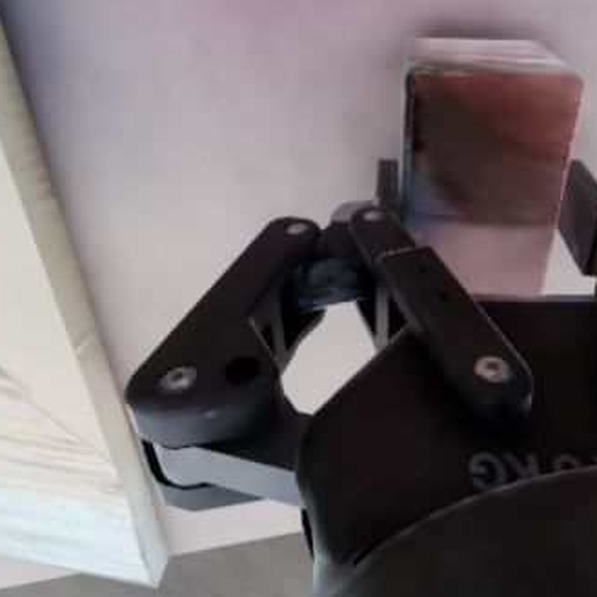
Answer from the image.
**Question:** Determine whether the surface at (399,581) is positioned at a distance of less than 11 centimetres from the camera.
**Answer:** Yep.

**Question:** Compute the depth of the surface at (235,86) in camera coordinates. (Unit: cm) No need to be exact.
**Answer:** 18 centimetres.

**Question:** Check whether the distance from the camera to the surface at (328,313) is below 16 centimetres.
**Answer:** Nope.

